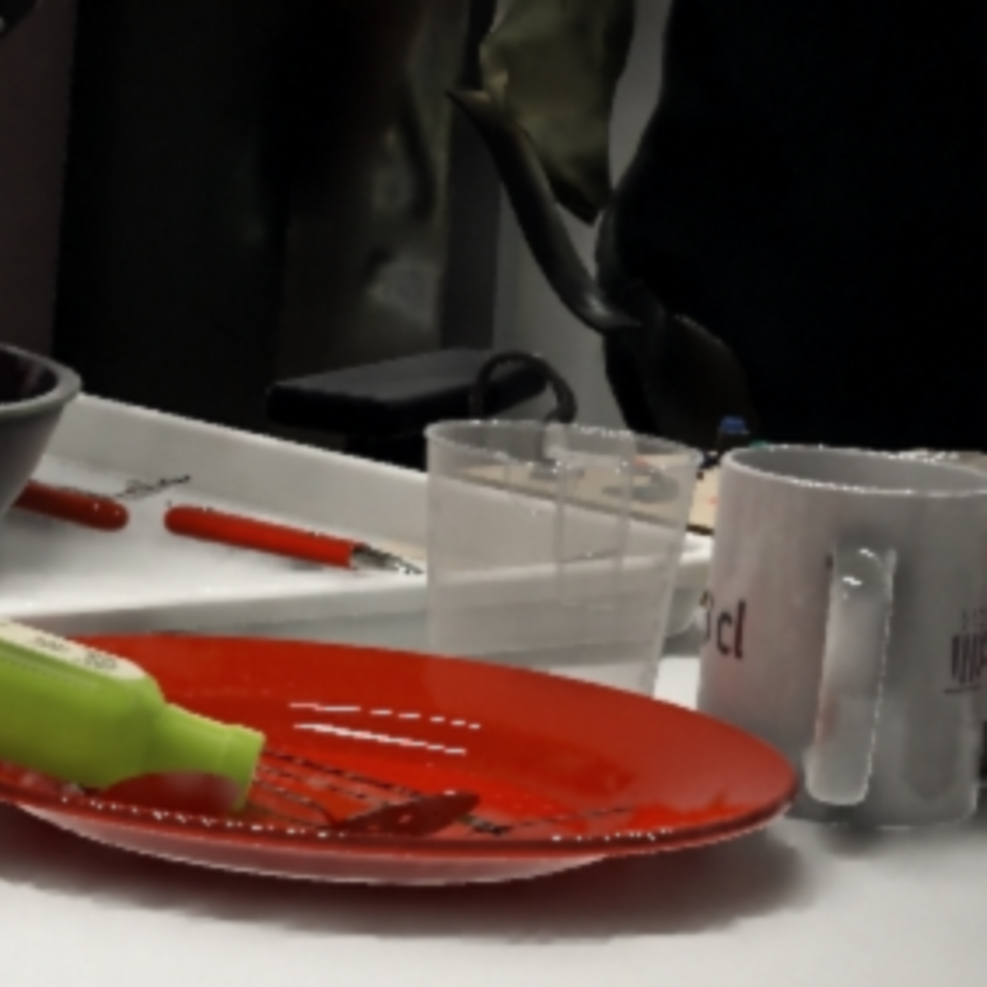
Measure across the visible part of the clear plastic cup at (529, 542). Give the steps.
True size ≈ 7.5 cm
Endpoints: (427, 522), (678, 571)
Size in pixels = √((678 - 427)² + (571 - 522)²) = 256 px
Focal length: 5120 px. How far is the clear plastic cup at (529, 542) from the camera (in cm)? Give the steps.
Depth = focal length · true size / size in pixels = 5120 · 7.5 / 256 = 150.0 cm
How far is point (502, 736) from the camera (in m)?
1.45
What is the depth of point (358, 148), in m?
2.97
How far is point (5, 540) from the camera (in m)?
1.75
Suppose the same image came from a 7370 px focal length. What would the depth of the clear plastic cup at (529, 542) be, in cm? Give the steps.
Depth = focal length · true size / size in pixels = 7370 · 7.5 / 256 = 215.9 cm
